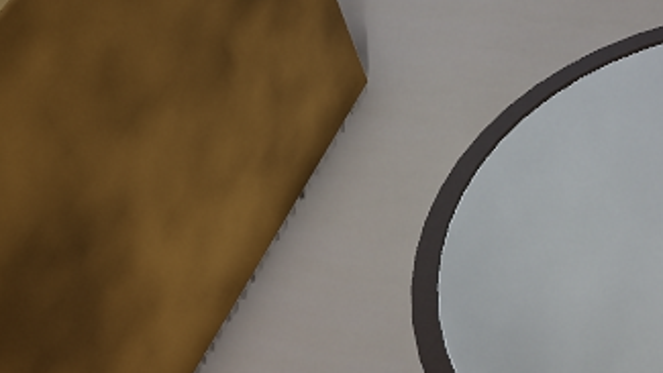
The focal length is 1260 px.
the point at 390,15 camera distance:
13 inches
farther target (the point at 5,15, the point at 621,45):
The point at 5,15
deeper object, the point at 217,325 vs the point at 527,296:
The point at 217,325
the point at 180,139 / the point at 5,15 distance:
2 inches
the point at 559,257 → the point at 390,15 length:
6 inches
distance from camera to the point at 180,139:
10 inches
the point at 621,45 ↔ the point at 217,325 distance:
5 inches
the point at 559,257 depth from viewpoint:
7 inches
